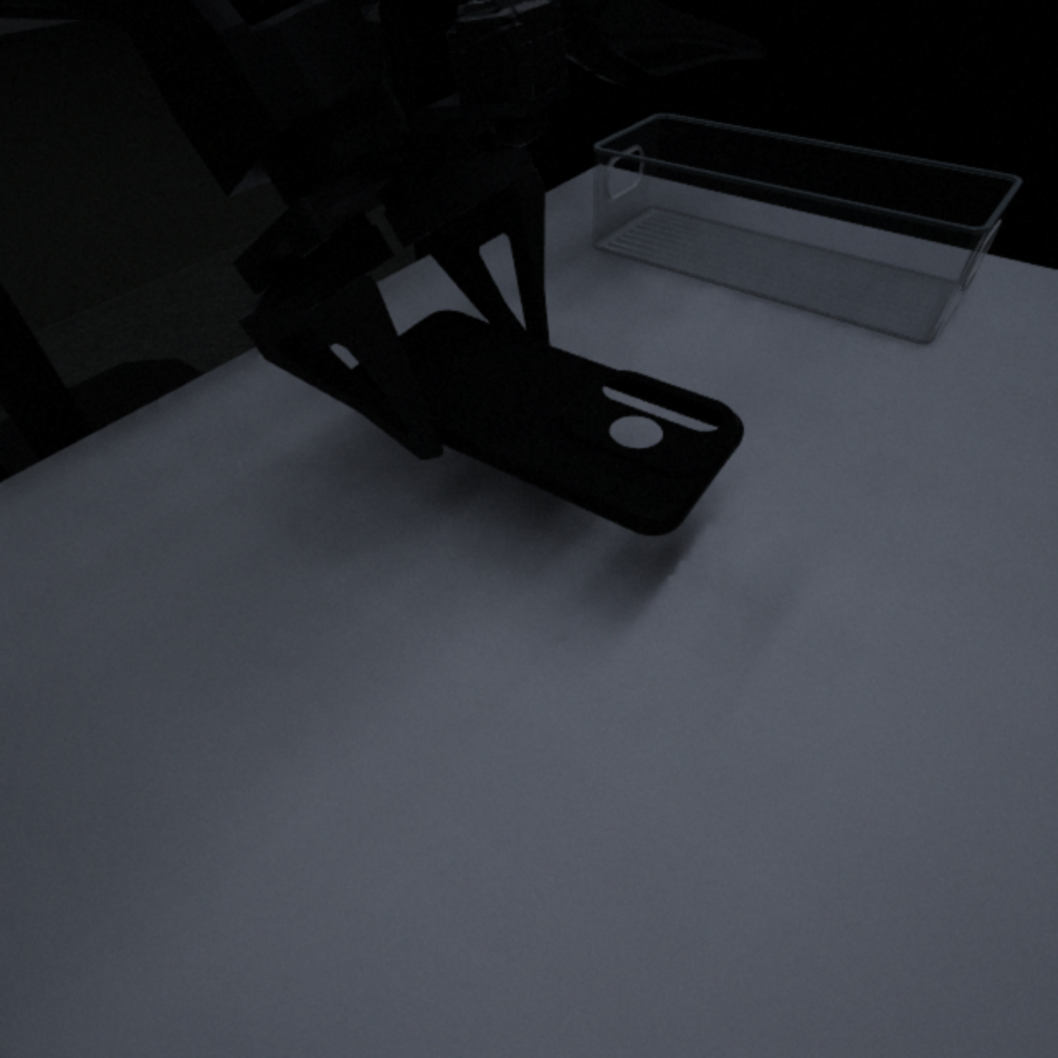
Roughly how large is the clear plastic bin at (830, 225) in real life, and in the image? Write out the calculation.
Physical span ≈ 25.0 cm
Edge pixels: (593, 191), (981, 262)
Span in pixels = √((981 − 593)² + (262 − 191)²) = 394 px
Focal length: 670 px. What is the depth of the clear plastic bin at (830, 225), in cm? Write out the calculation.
Distance = focal length × physical span / span in pixels = 670 × 25.0 / 394 = 42.5 cm
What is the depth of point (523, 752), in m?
0.236
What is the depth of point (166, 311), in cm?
174.4
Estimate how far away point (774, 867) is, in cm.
20.8
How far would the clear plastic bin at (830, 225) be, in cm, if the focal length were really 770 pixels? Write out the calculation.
Distance = focal length × physical span / span in pixels = 770 × 25.0 / 394 = 48.9 cm
